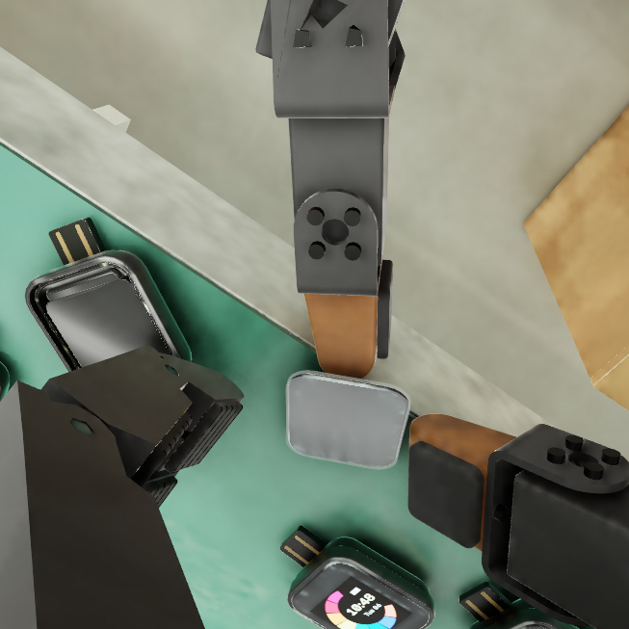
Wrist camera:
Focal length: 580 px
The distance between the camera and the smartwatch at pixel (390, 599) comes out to 8 in.
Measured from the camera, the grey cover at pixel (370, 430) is 7 in away.
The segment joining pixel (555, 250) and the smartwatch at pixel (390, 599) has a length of 25 in.
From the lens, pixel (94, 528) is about 3 in away.
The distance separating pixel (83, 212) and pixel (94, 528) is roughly 4 in.
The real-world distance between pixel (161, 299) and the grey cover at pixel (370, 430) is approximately 3 in.
